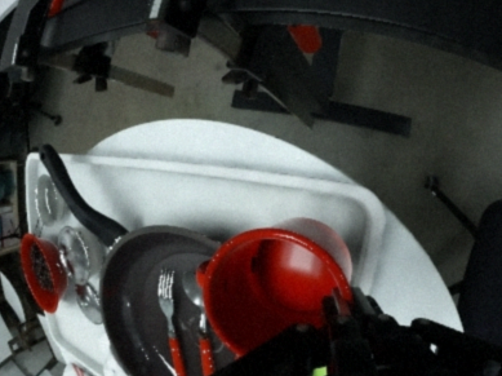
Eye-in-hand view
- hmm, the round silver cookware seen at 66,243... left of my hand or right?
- Left
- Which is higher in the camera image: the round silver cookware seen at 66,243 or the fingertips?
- The round silver cookware seen at 66,243
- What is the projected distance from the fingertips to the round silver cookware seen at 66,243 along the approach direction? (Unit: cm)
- 20.3cm
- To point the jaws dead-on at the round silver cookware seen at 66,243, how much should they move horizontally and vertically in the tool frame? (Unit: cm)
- 39.3cm to the left and 2.1cm down
